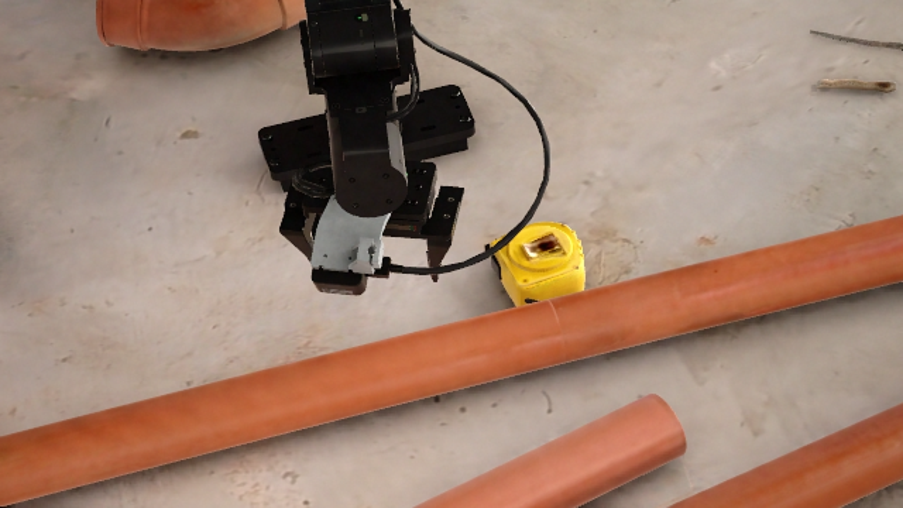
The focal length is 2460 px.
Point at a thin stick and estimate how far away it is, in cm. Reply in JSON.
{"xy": [865, 41], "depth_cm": 240.6}
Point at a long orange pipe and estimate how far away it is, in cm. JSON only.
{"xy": [344, 383], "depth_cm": 205.7}
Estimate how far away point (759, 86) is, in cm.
237.2
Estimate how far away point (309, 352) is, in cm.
215.9
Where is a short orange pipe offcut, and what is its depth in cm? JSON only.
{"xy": [631, 450], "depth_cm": 198.5}
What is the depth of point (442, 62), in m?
2.435
